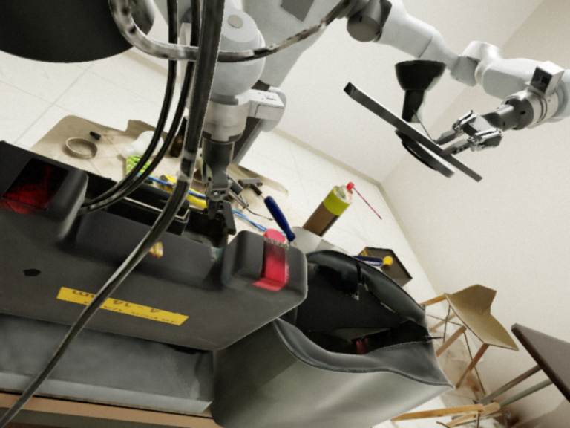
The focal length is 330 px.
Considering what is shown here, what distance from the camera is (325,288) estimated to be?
1.636 feet

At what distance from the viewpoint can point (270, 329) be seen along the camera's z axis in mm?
395

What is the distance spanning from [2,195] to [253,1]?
0.79 meters

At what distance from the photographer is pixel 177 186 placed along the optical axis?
224 millimetres

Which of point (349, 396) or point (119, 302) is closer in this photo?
point (119, 302)

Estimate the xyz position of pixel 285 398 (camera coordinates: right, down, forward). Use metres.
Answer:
(0.000, 0.228, 0.403)

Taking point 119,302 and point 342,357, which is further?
point 342,357

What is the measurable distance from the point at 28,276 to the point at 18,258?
35mm

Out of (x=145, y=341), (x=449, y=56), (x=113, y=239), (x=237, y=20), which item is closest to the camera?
(x=113, y=239)

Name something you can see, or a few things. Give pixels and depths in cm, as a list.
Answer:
- beige chair [473, 315]: 190.8 cm
- curved grey tube [172, 54]: 19.7 cm

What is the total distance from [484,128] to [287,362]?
23.40 inches

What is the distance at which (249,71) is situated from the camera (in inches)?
15.78

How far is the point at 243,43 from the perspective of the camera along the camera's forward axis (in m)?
0.38

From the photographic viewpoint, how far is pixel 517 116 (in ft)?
2.14

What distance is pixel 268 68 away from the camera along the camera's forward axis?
2.986ft

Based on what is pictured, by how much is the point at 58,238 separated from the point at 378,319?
482 millimetres

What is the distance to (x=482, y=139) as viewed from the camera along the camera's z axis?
0.64 meters

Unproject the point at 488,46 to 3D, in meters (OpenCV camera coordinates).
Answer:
(0.561, -0.461, 0.901)
